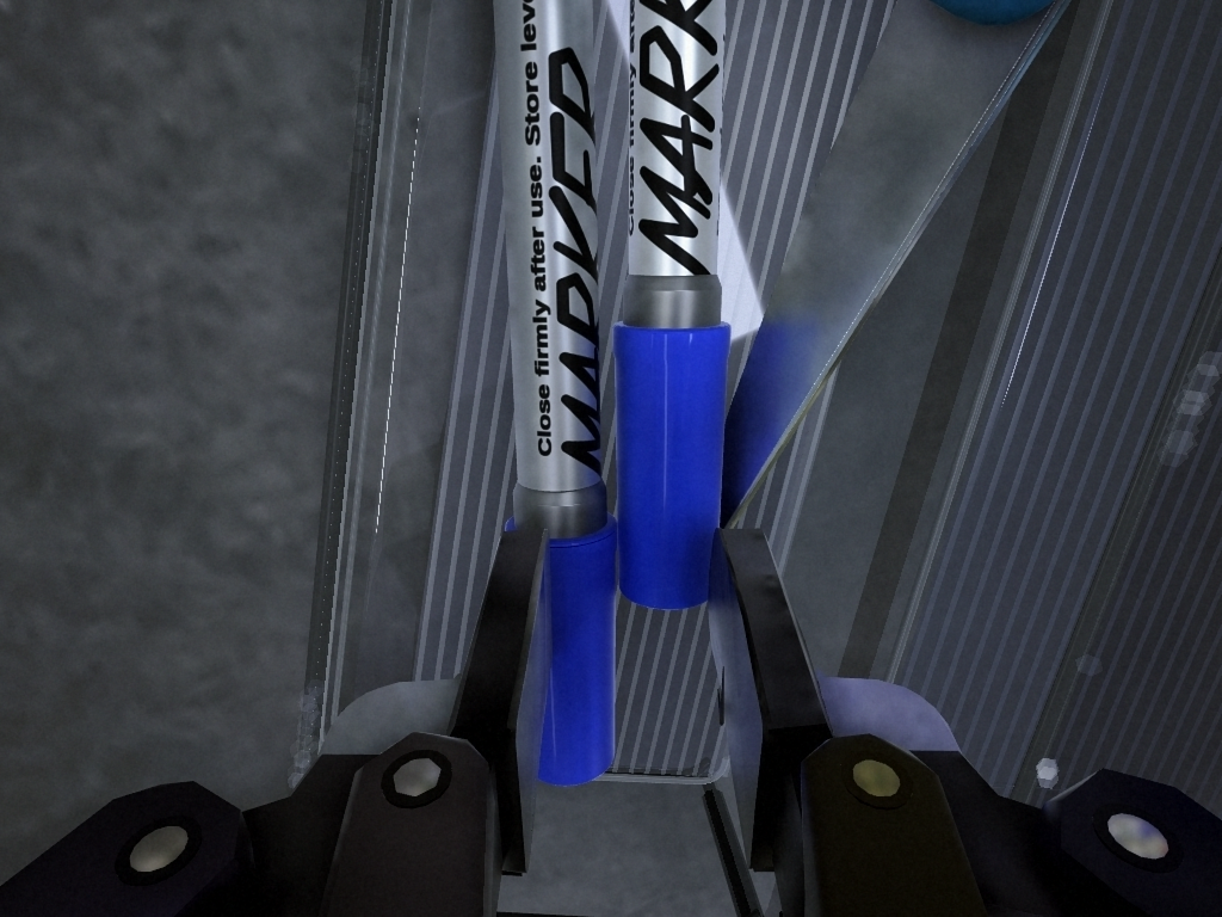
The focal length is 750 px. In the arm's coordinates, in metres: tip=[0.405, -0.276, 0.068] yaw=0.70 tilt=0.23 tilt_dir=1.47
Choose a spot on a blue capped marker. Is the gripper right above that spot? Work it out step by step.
Blue capped marker: at (562, 265)
Where the gripper would land: (606, 534)
Error right in the picture ≈ -0.007 m
Error up in the picture ≈ 0.045 m
Picture right, in the arm's axes = (cos(yaw), sin(yaw)) = (cos(0.70), sin(0.70)) = (0.765, 0.644)
Picture up, in the arm's axes = (-sin(yaw), cos(yaw)) = (-0.644, 0.765)
Move = error right * picture right + error up * picture up = -0.007 * (0.765, 0.644) + 0.045 * (-0.644, 0.765) = (-0.034, 0.030) m
Goal = tip + move = (0.405, -0.276) + (-0.034, 0.030) = (0.371, -0.246) m
Length of the move = sqrt((-0.034)^2 + 0.030^2) = 0.045 m
Lined up (within 0.02 m)? 0.045 >= 0.02, so no
